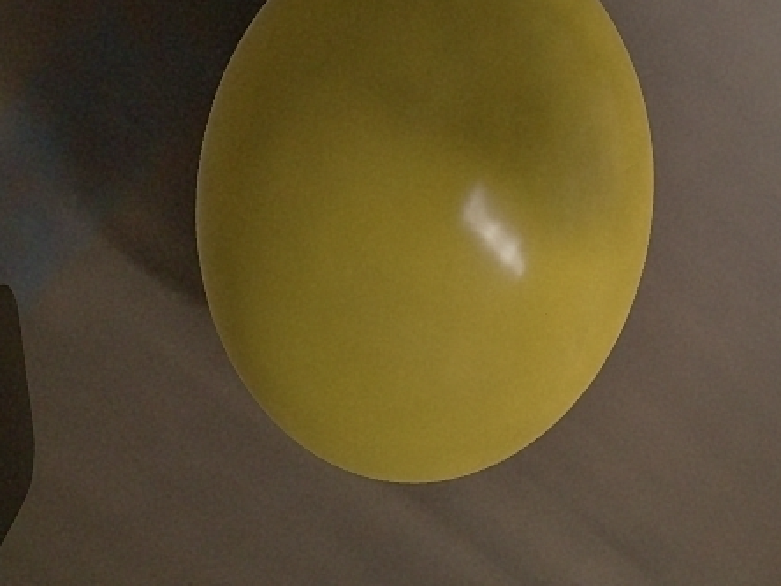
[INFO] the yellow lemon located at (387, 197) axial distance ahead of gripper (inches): 1.1
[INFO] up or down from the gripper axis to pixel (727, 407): down
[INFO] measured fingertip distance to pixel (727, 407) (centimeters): 11.3
